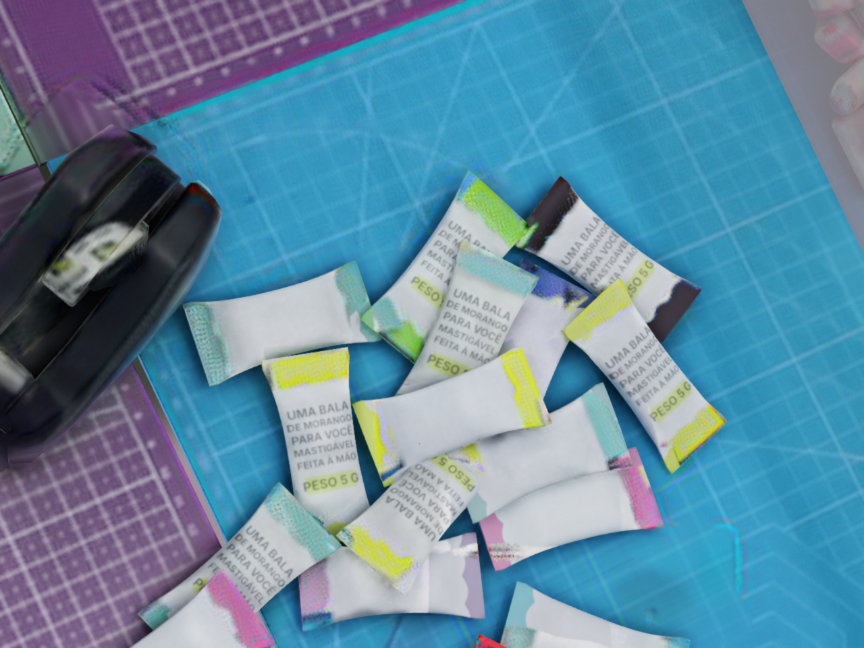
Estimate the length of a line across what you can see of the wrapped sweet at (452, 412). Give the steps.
Real size ≈ 5.8 cm
Endpoints: (367, 445), (535, 381)
Size in pixels = √((535 - 367)² + (445 - 381)²) = 180 px
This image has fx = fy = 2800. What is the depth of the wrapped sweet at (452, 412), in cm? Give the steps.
Depth = focal length · real size / size in pixels = 2800 · 5.8 / 180 = 90.2 cm
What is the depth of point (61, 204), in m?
0.843
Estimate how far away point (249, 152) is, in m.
0.910
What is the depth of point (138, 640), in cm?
85.8
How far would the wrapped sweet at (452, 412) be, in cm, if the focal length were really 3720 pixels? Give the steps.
Depth = focal length · real size / size in pixels = 3720 · 5.8 / 180 = 119.9 cm
